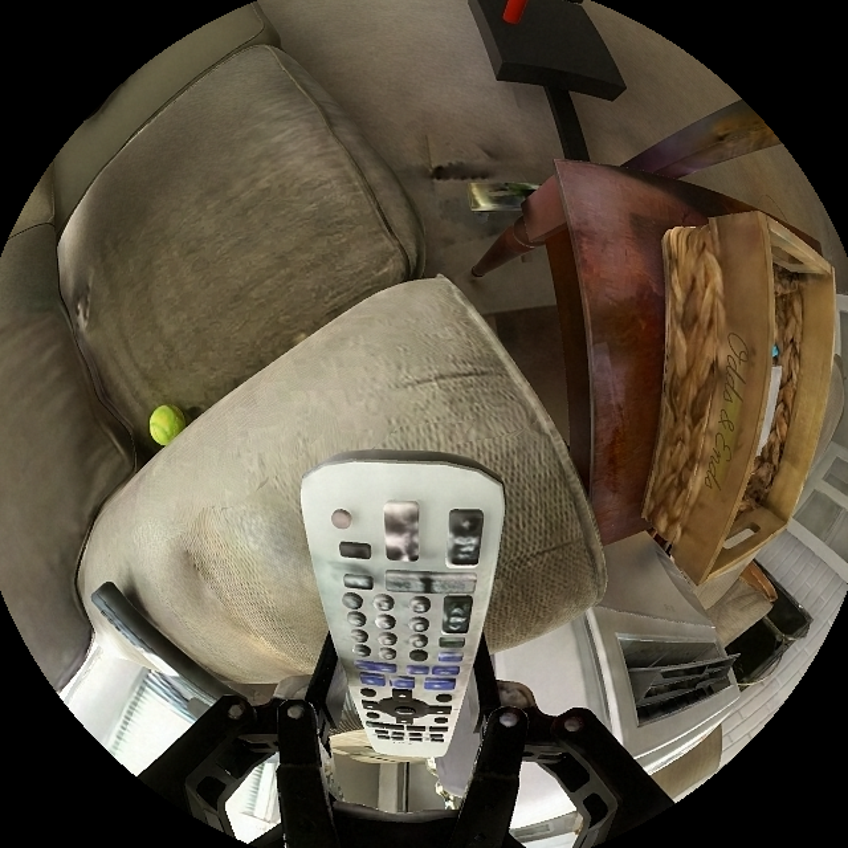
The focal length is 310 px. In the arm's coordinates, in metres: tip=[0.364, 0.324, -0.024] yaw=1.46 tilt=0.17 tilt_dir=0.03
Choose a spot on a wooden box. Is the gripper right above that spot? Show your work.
Wooden box: at (713, 365)
Going straight down, the gripper lands at: (408, 585)
Gap right in the picture: about 0.234 m
Gap up in the picture: about 0.109 m
Picture right, in the arm's axes = (cos(yaw), sin(yaw)) = (cos(1.46), sin(1.46)) = (0.111, 0.994)
Picture up, in the arm's axes = (-sin(yaw), cos(yaw)) = (-0.994, 0.111)
Move = gap right * picture right + gap up * picture up = 0.234 * (0.111, 0.994) + 0.109 * (-0.994, 0.111) = (-0.082, 0.245) m
Target = tip + move = (0.364, 0.324) + (-0.082, 0.245) = (0.282, 0.569) m
Distance to move = sqrt((-0.082)^2 + 0.245^2) = 0.258 m
Lined up (within 0.02 m)? 0.258 >= 0.02, so no
